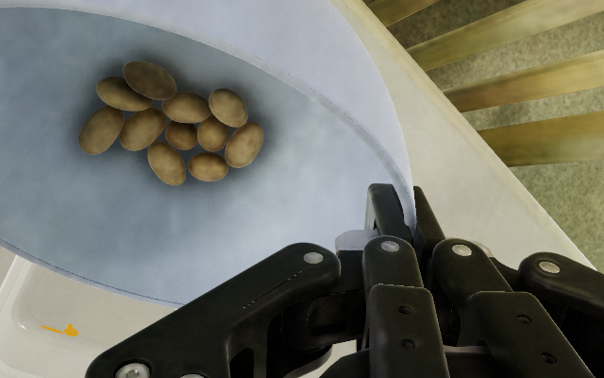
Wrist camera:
<question>Does aligning the hand with the nut seen at (148, 84) involve moving right? (Y/N)</question>
<answer>N</answer>
<question>How far forward along the tool axis does the nut seen at (148, 84) sit relative to the gripper's fingertips? Tell me briefly.</question>
<answer>4.3 centimetres ahead.</answer>
<question>Give the vertical distance between the gripper's pointing direction and the nut seen at (148, 84) in the hand-mounted camera view. Answer in a sentence.</question>
<answer>Shift 3.0 centimetres up to line up.</answer>
